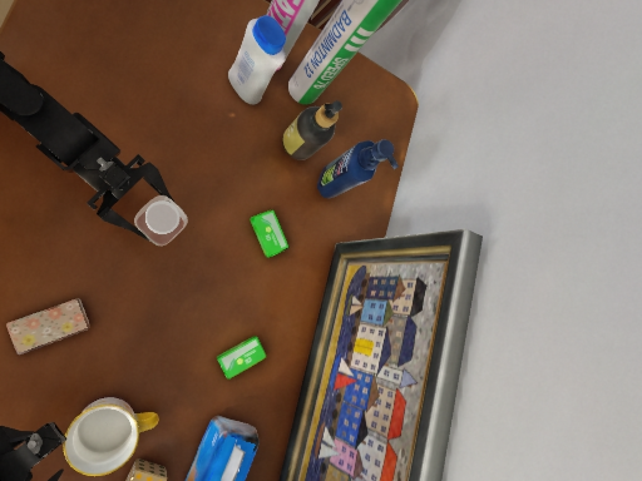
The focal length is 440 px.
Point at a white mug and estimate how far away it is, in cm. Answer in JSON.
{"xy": [98, 446], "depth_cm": 73.5}
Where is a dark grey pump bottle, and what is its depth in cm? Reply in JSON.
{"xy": [294, 144], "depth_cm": 86.7}
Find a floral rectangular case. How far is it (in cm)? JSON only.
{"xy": [64, 325], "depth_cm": 72.6}
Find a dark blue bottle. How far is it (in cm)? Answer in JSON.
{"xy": [337, 179], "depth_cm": 84.4}
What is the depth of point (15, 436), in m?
0.516
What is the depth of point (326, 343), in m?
0.874
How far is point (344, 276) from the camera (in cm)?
90.0
